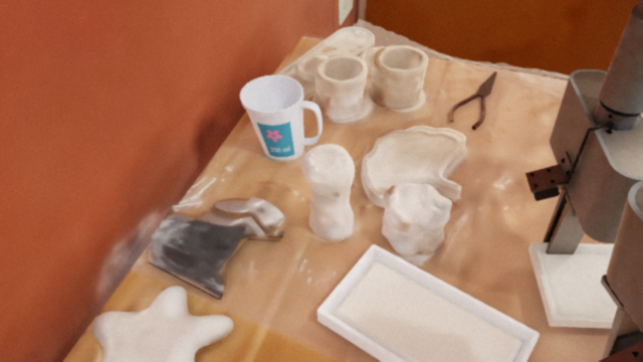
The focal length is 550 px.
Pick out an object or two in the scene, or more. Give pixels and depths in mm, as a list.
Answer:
- off-white jar (332,82): 794 mm
- off-white fan-shaped dish (382,164): 746 mm
- white rectangular tray (374,313): 582 mm
- white plastic mug (282,111): 715 mm
- white starfish ornament (118,340): 558 mm
- off-white hourglass-shaped vase (336,214): 643 mm

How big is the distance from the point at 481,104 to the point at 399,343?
0.448 meters

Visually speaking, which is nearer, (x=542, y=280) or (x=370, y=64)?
(x=542, y=280)

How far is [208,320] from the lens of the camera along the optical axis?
0.576 m

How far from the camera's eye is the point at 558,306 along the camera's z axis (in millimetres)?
573

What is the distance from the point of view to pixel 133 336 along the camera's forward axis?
560 mm

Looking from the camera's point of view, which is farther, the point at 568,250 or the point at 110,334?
the point at 568,250

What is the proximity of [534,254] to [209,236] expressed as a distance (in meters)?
0.378

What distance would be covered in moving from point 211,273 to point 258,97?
26.9 cm

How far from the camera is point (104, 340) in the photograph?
1.852ft

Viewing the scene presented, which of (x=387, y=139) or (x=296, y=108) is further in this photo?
(x=387, y=139)

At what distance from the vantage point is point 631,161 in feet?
1.494

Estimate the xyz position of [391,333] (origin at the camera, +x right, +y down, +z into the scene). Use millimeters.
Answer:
(72, 156, 565)

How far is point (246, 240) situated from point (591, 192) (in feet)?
1.249

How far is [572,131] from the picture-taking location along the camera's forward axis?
534 millimetres

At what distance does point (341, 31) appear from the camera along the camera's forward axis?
101.4 centimetres

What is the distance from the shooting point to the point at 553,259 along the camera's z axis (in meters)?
0.615

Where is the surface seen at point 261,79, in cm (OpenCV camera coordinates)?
(-8.4, -14.1, 77.1)
